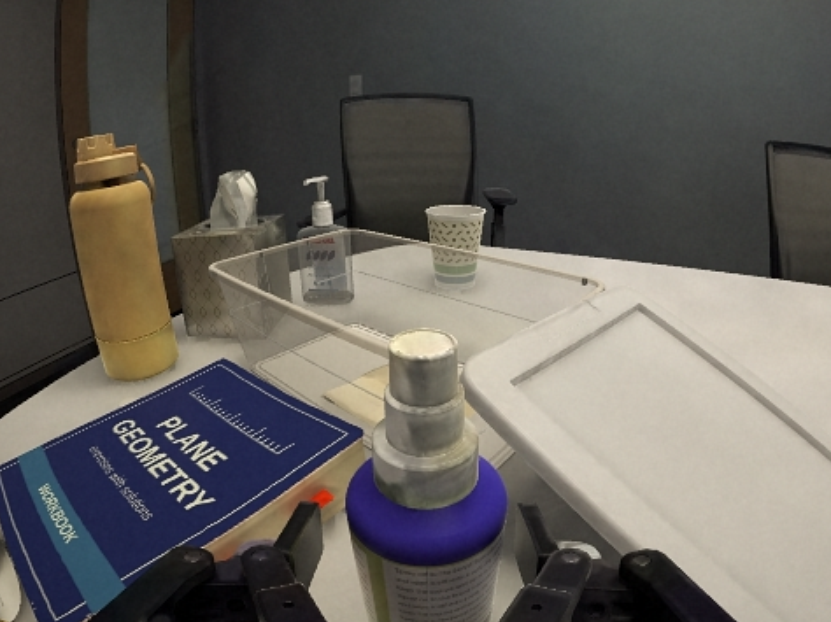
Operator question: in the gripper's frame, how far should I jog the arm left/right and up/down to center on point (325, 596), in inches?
In gripper coordinates, pointing the fingers straight at point (325, 596) calls for a shift of 2.2 inches to the left and 3.5 inches down.

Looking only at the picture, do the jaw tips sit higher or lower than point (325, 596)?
In the picture, the jaw tips appear higher than point (325, 596).

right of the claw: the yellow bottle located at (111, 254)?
No.

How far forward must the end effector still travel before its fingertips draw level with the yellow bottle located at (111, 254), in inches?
About 9.1 inches, forward only.

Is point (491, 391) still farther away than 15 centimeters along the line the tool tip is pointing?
No.

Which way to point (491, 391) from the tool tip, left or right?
I'm going with right.

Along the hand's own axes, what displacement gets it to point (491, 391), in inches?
You'd move 1.3 inches to the right, 1.4 inches up and 2.4 inches forward.

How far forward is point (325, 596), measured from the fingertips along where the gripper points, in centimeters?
That'd be 6.6 centimeters.

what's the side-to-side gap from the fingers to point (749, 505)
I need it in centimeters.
I'd say 17.2 centimeters to the right.

